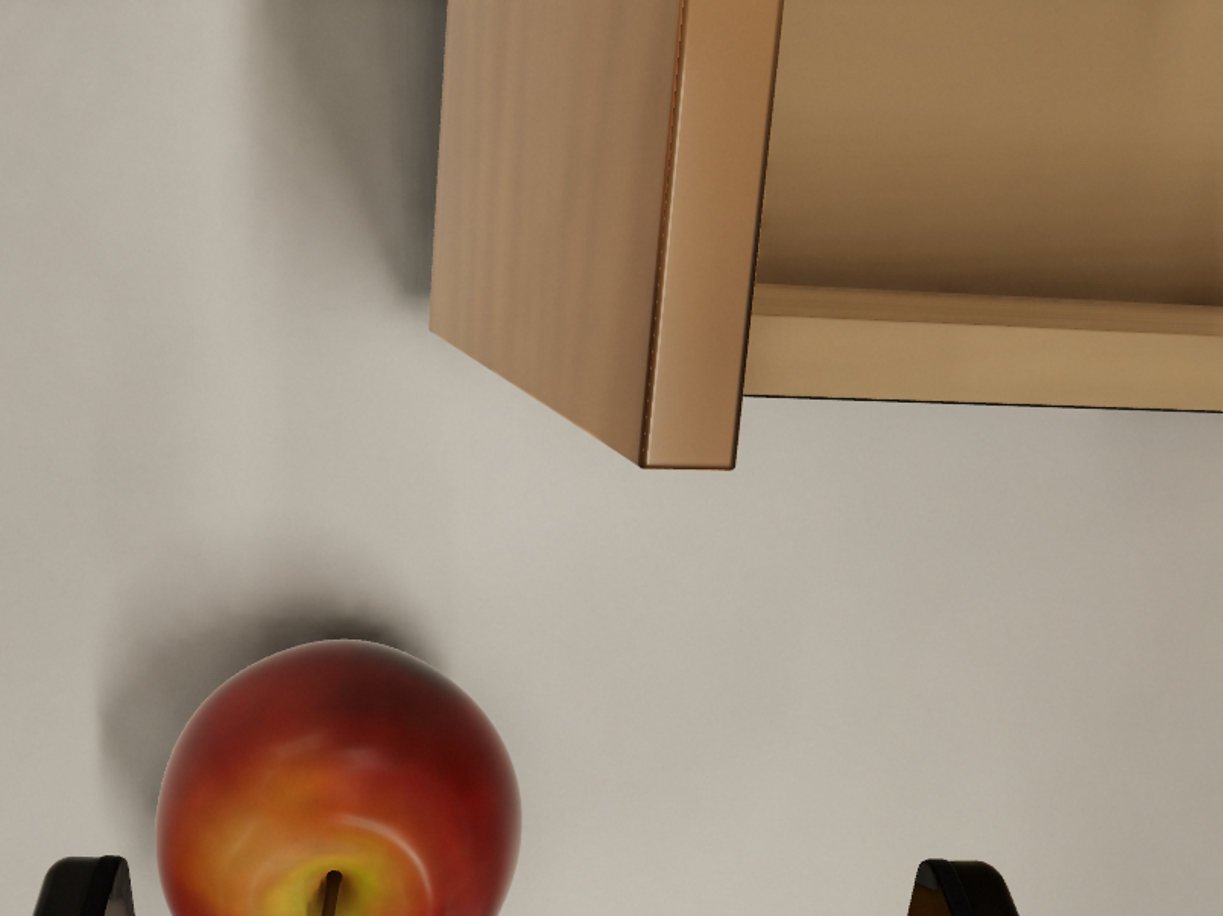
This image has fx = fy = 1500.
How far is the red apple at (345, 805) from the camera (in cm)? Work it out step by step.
Actual span ≈ 7.9 cm
Endpoints: (156, 805), (520, 805)
Span in pixels = 520 − 156 = 364 px
Depth = focal length × actual span / span in pixels = 1500 × 7.9 / 364 = 32.6 cm
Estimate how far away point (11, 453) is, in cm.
35.2
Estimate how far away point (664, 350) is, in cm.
20.0
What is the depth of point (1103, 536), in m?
0.41
